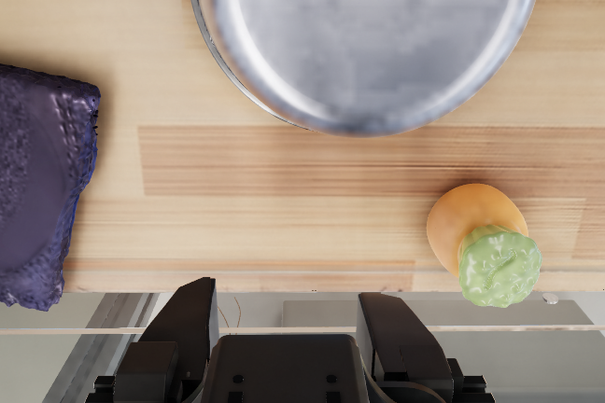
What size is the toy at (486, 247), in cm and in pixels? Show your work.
True span ~ 5.1 cm
Opposite edges: (449, 191), (522, 300)
Span in pixels = sqrt((522 - 449)**2 + (300 - 191)**2) = 131 px
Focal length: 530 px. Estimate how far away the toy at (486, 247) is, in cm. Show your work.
Depth = focal length * true span / span in pixels = 530 * 5.1 / 131 = 20.6 cm
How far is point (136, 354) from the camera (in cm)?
13.2
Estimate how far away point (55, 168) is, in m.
0.202
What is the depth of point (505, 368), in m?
0.526
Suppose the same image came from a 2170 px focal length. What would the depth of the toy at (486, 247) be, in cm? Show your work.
Depth = focal length * true span / span in pixels = 2170 * 5.1 / 131 = 84.5 cm
